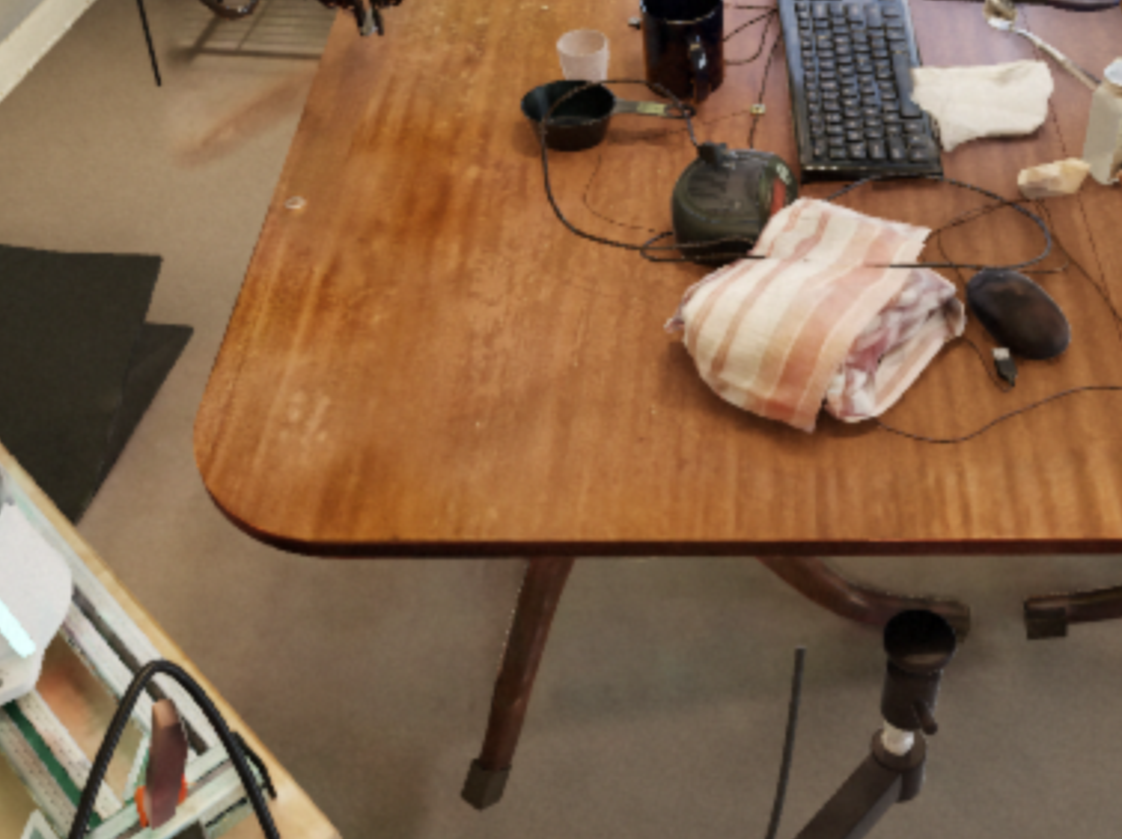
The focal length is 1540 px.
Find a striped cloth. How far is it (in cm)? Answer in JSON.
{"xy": [751, 346], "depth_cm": 120.1}
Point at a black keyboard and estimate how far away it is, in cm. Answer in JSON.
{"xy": [852, 120], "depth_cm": 149.0}
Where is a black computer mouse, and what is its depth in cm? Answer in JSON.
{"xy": [1031, 334], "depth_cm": 126.0}
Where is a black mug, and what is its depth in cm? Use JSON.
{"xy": [691, 52], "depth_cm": 149.5}
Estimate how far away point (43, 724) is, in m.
1.033
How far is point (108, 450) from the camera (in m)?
2.365
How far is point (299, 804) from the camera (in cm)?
101.8
